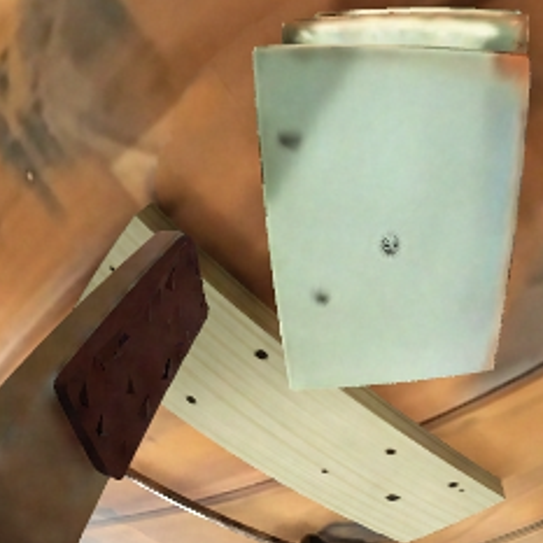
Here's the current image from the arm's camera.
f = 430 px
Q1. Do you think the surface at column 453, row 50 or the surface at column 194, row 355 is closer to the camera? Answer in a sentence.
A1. That would be the surface at column 453, row 50.

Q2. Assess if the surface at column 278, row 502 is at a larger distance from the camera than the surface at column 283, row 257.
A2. Yes

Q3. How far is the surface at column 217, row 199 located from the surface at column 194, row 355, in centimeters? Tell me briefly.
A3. ~5.0 centimeters

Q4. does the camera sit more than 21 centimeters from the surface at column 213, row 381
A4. No

